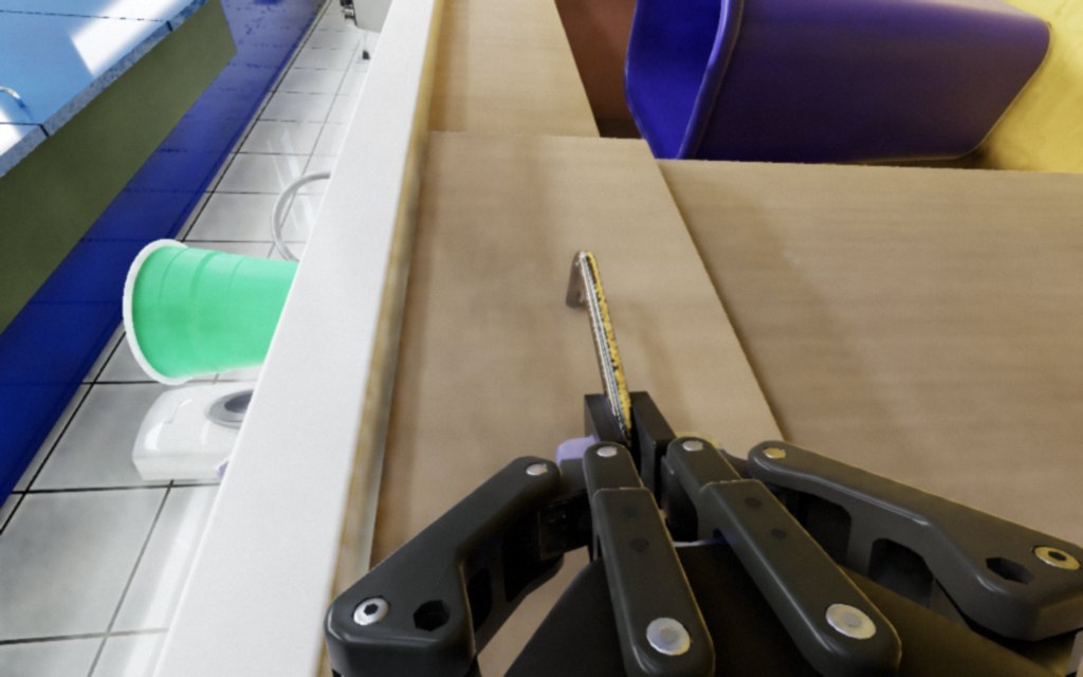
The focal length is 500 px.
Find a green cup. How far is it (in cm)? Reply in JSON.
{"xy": [187, 292], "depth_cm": 28.5}
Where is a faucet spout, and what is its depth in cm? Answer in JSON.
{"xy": [297, 185], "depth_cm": 99.0}
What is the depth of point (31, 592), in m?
0.661
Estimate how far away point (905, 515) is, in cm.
9.6
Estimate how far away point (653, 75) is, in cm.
95.4
